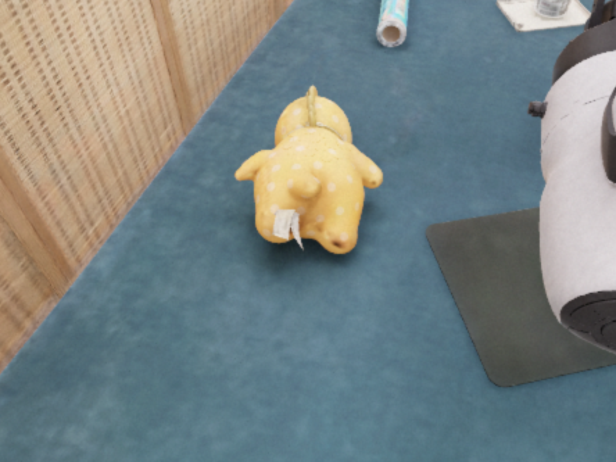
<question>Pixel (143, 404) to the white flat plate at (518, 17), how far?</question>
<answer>That's roughly 33.6 inches.</answer>
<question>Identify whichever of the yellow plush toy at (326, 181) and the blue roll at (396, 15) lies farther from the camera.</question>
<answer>That would be the blue roll.</answer>
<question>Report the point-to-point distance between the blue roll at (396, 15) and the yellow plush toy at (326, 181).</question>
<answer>Estimated: 16.8 inches.</answer>
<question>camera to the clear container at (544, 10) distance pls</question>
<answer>Looks like 36.5 inches.</answer>
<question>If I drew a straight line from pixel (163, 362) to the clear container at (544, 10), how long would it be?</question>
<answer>~32.8 inches</answer>
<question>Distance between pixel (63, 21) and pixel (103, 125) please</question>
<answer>~7.7 inches</answer>
